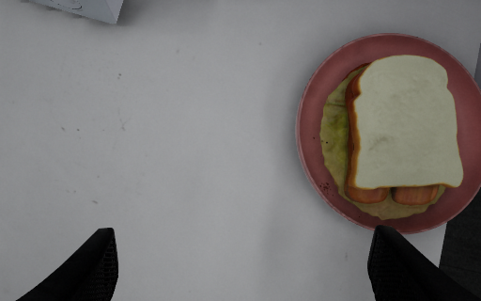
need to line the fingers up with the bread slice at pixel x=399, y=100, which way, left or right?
right
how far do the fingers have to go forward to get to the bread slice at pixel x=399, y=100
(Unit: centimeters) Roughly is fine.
25 centimeters
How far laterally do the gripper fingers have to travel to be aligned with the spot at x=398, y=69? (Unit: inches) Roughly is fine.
right by 6 inches
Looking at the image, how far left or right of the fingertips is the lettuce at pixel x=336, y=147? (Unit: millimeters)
right by 97 millimeters
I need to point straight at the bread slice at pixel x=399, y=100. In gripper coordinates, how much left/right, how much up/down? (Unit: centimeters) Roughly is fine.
right by 15 centimeters, then down by 3 centimeters
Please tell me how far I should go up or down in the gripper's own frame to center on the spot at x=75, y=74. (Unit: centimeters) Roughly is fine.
down by 2 centimeters
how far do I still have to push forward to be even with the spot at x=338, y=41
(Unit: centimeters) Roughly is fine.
34 centimeters
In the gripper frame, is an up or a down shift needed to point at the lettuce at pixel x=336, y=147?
down
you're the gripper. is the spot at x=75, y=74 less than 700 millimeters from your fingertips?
yes
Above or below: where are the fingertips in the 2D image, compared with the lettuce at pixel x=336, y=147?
below
